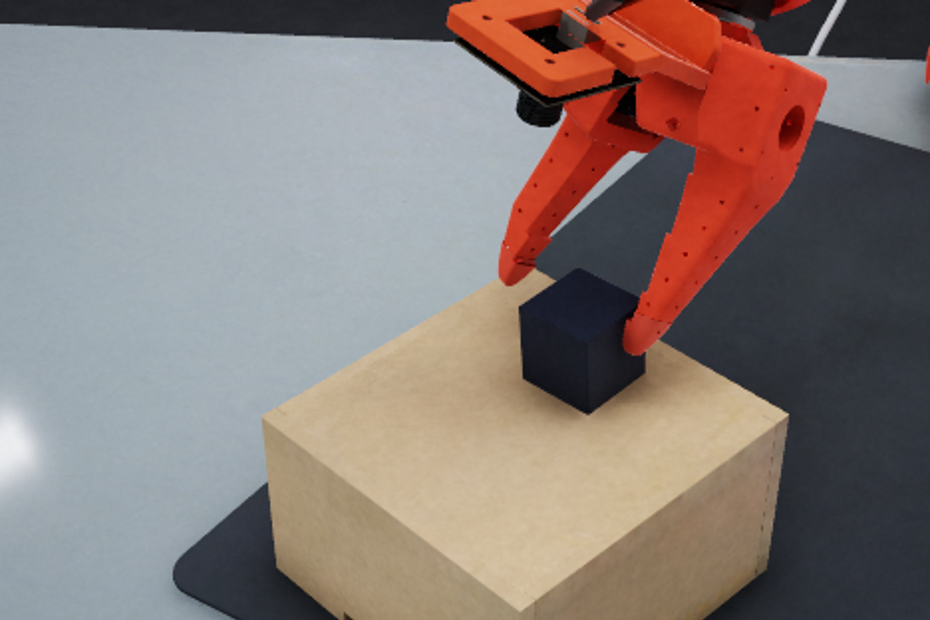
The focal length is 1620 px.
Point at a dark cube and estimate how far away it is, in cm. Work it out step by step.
Pixel: (581, 303)
Opposite edges: (554, 395), (610, 282)
Size in pixels = √((610 − 554)² + (395 − 282)²) = 126 px
Actual size ≈ 4.1 cm
Distance = focal length × actual size ÷ size in pixels = 1620 × 4.1 ÷ 126 = 52.7 cm
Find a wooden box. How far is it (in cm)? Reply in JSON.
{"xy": [456, 563], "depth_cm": 47.0}
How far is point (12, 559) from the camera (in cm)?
58.2
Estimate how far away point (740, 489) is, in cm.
51.4
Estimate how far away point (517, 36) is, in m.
0.438
